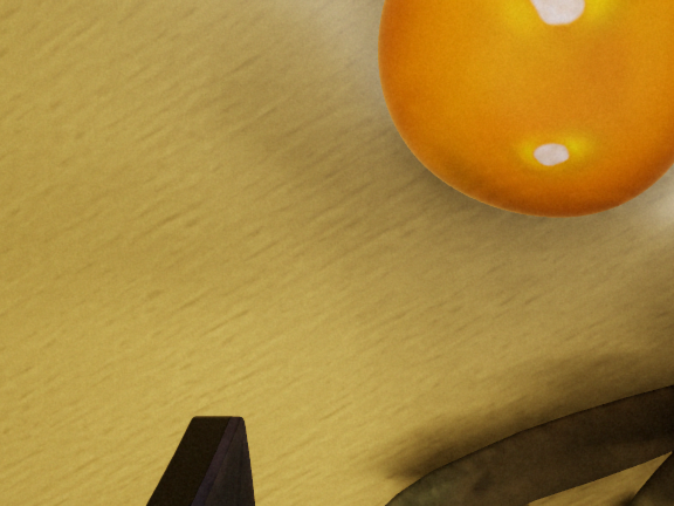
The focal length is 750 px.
how much distance between gripper fingers and point (327, 465) 0.151 metres
I need the distance between the fingertips and point (556, 258). 0.111 metres
